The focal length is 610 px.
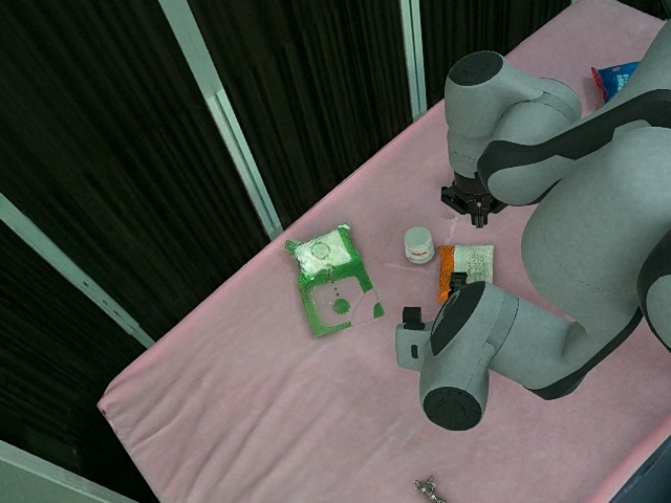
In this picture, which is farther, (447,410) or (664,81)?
(447,410)

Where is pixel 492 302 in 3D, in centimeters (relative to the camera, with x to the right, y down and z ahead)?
(18.5, 6.0, 71.6)

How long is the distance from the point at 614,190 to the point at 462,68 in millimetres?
412

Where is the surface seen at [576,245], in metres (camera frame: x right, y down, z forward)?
(0.189, -0.005, 0.477)

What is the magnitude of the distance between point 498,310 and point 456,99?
28.6 cm

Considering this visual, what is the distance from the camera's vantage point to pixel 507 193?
0.76 m

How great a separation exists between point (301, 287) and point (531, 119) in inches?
21.40

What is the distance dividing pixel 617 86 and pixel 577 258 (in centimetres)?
87.2

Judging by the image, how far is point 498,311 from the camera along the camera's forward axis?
71.1 centimetres

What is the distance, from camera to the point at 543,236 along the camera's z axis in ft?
1.68

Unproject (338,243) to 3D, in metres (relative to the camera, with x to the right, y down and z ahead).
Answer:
(0.005, -0.015, 1.161)

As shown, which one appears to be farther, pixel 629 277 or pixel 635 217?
pixel 629 277

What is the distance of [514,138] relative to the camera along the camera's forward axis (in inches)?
29.39

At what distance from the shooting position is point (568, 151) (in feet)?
2.26

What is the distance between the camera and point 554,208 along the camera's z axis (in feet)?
1.63

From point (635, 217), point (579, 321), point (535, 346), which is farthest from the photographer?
point (535, 346)

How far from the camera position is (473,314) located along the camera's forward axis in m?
0.71

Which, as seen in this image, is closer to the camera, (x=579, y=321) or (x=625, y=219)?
(x=625, y=219)

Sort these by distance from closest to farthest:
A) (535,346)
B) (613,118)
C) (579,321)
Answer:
(579,321)
(613,118)
(535,346)

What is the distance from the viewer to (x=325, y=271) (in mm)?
1151

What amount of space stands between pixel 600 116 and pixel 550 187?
110 millimetres

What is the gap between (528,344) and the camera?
705 millimetres

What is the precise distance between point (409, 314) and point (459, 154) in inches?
9.59
